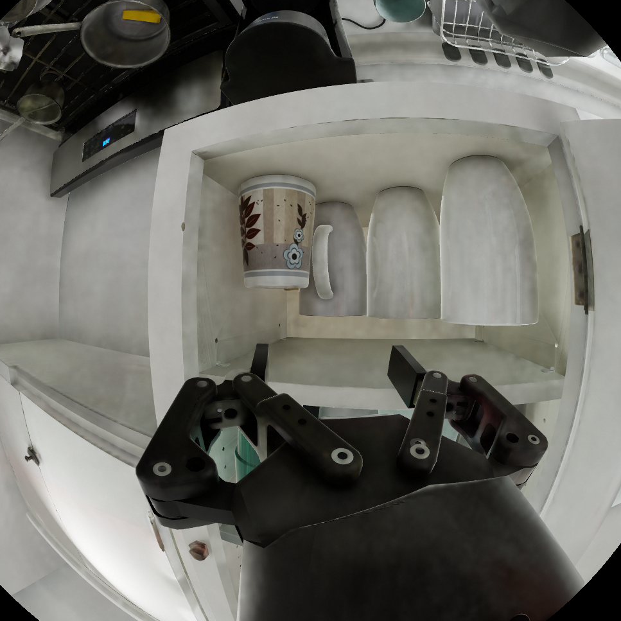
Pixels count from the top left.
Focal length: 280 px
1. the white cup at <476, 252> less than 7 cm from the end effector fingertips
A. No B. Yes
A
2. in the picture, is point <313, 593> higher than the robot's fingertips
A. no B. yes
A
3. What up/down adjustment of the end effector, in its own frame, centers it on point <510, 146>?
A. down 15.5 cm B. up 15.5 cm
B
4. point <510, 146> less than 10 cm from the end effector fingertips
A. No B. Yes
A
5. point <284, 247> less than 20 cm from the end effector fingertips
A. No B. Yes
B
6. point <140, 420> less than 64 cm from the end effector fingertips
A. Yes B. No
A
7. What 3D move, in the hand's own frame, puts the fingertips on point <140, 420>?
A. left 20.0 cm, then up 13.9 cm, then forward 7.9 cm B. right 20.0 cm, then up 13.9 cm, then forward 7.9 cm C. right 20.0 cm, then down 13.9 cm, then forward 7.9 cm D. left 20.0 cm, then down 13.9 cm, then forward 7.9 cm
D
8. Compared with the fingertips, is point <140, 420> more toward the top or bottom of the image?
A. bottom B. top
A
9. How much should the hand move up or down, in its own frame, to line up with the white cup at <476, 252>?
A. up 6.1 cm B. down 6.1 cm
A
